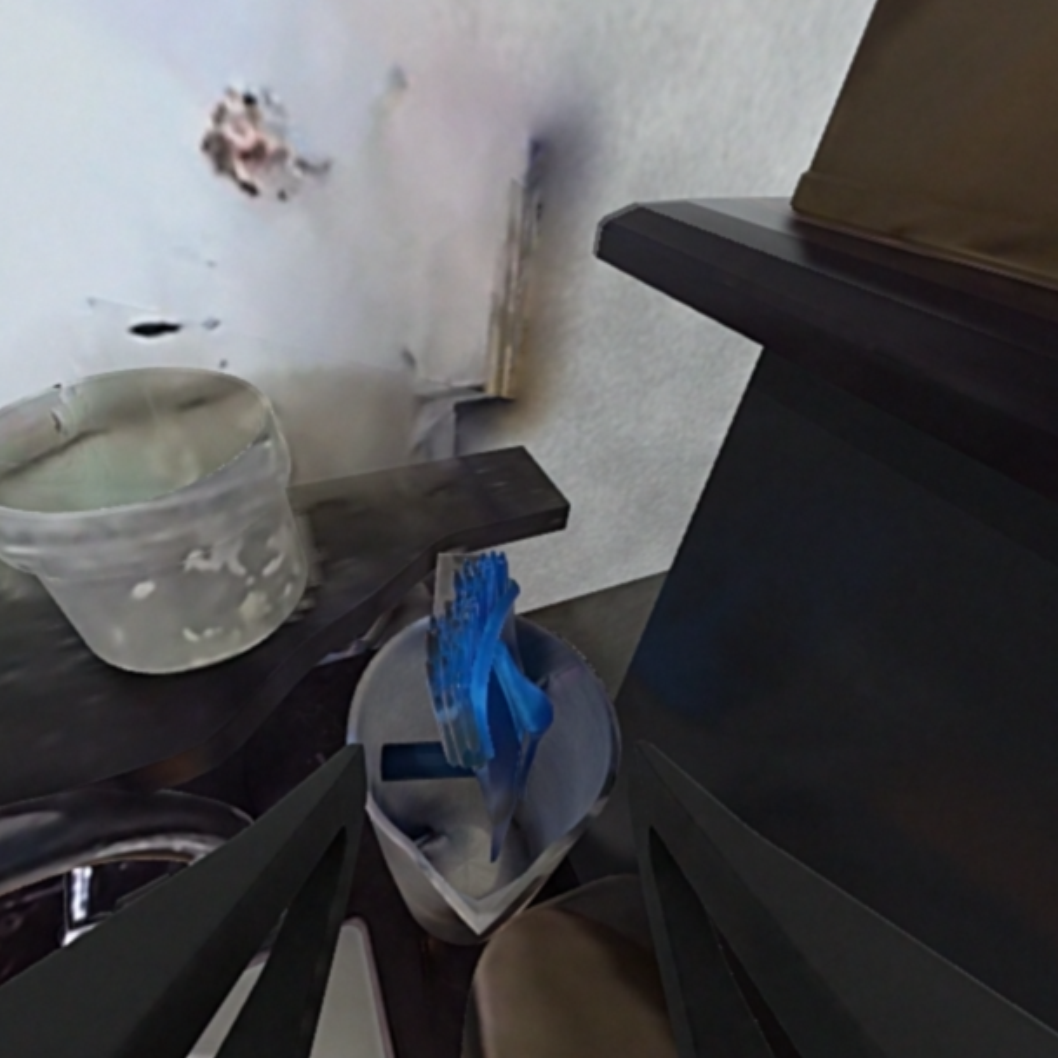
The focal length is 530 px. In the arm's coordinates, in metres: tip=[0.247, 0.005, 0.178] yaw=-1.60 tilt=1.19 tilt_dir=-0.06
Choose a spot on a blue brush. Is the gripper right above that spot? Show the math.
Blue brush: at (463, 669)
Going straight down, the gripper lands at: (473, 907)
Gap right in the picture ≈ -0.008 m
Gap up in the picture ≈ 0.018 m
Picture right, in the arm's axes = (cos(yaw), sin(yaw)) = (cos(-1.60), sin(-1.60)) = (-0.029, -1.000)
Picture up, in the arm's axes = (-sin(yaw), cos(yaw)) = (1.000, -0.029)
Move = gap right × picture right + gap up × picture up = -0.008 × (-0.029, -1.000) + 0.018 × (1.000, -0.029) = (0.018, 0.007) m
New position = tip + move = (0.247, 0.005) + (0.018, 0.007) = (0.265, 0.012) m
Length of the move = √(0.018² + 0.007²) = 0.019 m
Lined up (within 0.02 m)? 0.019 < 0.02, so yes
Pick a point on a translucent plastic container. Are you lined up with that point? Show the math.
Translucent plastic container: at (160, 502)
Going straight down, the gripper lands at: (473, 907)
Gap right in the picture ≈ -0.091 m
Gap up in the picture ≈ 0.058 m
Picture right, in the arm's axes = (cos(yaw), sin(yaw)) = (cos(-1.60), sin(-1.60)) = (-0.029, -1.000)
Picture up, in the arm's axes = (-sin(yaw), cos(yaw)) = (1.000, -0.029)
Move = gap right × picture right + gap up × picture up = -0.091 × (-0.029, -1.000) + 0.058 × (1.000, -0.029) = (0.061, 0.089) m
New position = tip + move = (0.247, 0.005) + (0.061, 0.089) = (0.308, 0.094) m
Length of the move = √(0.061² + 0.089²) = 0.108 m
Lined up (within 0.02 m)? 0.108 ≥ 0.02, so no
